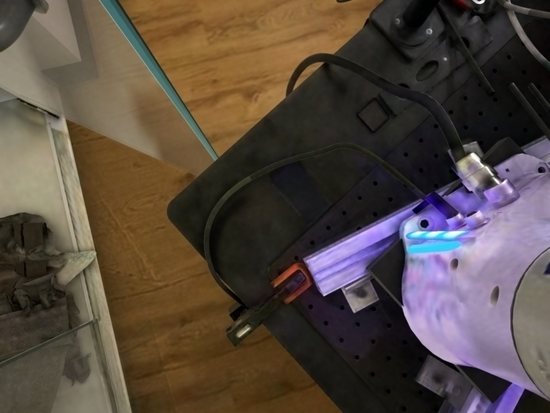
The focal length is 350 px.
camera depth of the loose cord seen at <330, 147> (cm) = 36.7
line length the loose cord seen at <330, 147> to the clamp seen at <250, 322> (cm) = 19.9
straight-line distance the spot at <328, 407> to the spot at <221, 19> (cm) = 133.5
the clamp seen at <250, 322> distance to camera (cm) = 36.5
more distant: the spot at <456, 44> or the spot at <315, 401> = spot at <315, 401>
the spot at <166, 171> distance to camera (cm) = 117.2
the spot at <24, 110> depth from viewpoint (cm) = 116.9
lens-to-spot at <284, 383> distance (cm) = 112.0
